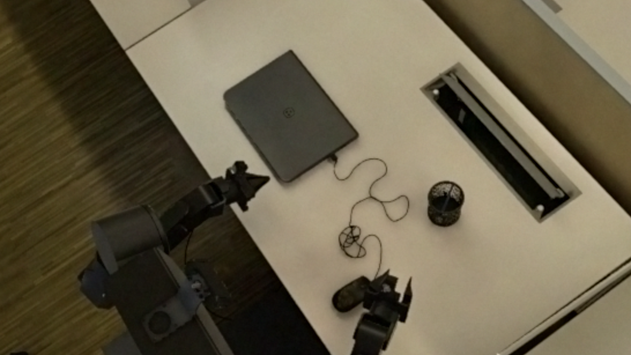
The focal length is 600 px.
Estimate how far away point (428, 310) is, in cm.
146.2
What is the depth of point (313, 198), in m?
1.589
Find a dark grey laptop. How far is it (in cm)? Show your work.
Location: (264, 108)
Opposite edges: (253, 142), (324, 90)
Apparent span = √((324 − 253)² + (142 − 90)²) = 88 px
Real span ≈ 24.5 cm
Depth = focal length × real span ÷ apparent span = 600 × 24.5 ÷ 88 = 167.0 cm
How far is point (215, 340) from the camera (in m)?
1.021
